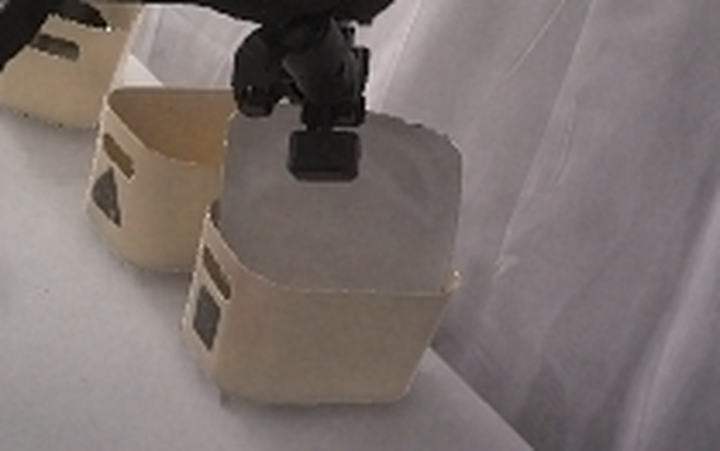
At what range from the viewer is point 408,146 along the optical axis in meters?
1.54

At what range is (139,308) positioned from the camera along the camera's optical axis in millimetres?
1662

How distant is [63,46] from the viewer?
1.95 metres

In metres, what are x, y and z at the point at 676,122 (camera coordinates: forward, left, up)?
(1.584, -0.313, 0.102)

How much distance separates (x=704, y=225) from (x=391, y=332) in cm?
32.3

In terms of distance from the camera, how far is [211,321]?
1562mm

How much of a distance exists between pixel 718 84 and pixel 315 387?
0.49 m

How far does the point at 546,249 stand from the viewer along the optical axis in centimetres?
172.2

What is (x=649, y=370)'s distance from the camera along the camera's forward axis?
162.4 centimetres

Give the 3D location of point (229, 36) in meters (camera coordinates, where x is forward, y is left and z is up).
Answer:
(2.192, 0.180, 0.261)

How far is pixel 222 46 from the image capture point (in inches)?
86.90

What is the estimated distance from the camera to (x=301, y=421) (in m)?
1.57

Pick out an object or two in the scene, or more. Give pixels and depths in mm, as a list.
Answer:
- cream bin [253, 318]: 1511 mm

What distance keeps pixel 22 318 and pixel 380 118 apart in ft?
1.34

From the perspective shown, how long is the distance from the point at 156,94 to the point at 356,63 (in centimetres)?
44.9
